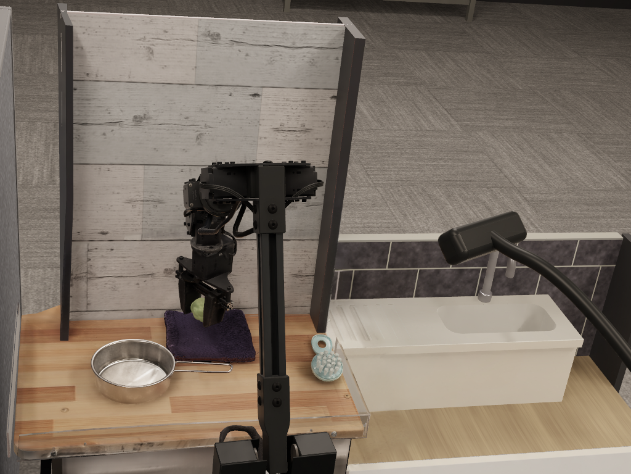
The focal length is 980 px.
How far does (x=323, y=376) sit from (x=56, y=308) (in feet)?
1.228

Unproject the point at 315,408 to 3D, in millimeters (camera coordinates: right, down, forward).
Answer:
(0, 206, 1182)

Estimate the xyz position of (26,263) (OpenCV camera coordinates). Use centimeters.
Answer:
(-75.3, 7.0, 255.4)

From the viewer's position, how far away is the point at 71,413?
1.124 metres

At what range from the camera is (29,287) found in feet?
8.051

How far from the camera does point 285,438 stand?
2.888ft

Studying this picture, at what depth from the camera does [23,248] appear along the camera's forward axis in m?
2.621

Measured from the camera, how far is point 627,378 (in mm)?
2393

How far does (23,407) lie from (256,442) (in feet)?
1.187

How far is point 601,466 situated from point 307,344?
1.480ft

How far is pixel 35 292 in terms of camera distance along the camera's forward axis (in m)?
2.437

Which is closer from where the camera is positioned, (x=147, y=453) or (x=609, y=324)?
(x=609, y=324)

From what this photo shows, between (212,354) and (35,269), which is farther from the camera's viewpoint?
(35,269)

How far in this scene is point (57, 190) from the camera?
115.97 inches

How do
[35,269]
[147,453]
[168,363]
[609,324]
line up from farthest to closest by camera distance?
1. [35,269]
2. [168,363]
3. [147,453]
4. [609,324]

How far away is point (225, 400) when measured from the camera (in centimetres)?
117.5

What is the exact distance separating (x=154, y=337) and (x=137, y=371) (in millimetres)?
81

